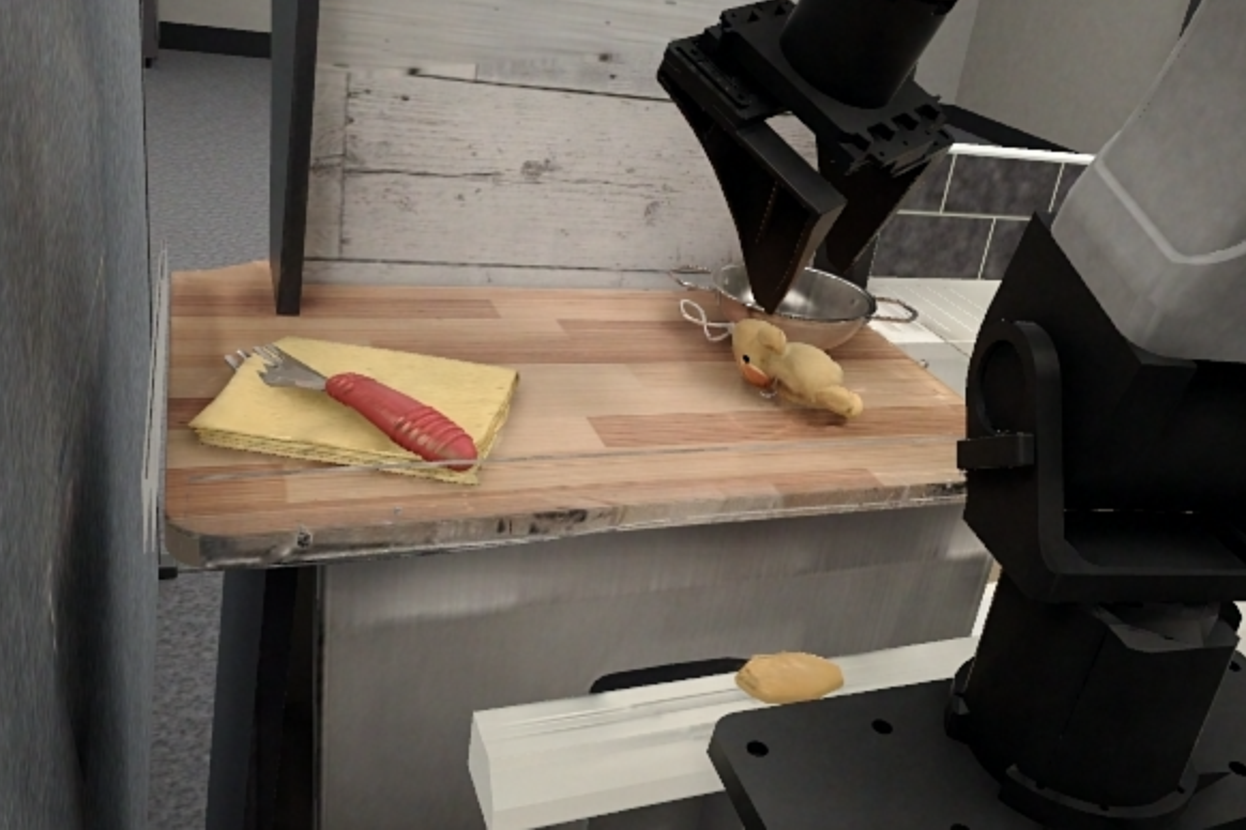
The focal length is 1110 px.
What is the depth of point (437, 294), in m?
0.632
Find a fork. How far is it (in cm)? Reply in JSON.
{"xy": [424, 422], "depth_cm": 44.5}
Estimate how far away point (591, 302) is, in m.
0.661
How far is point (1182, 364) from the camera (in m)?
0.249
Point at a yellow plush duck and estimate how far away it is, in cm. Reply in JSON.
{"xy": [754, 343], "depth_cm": 56.8}
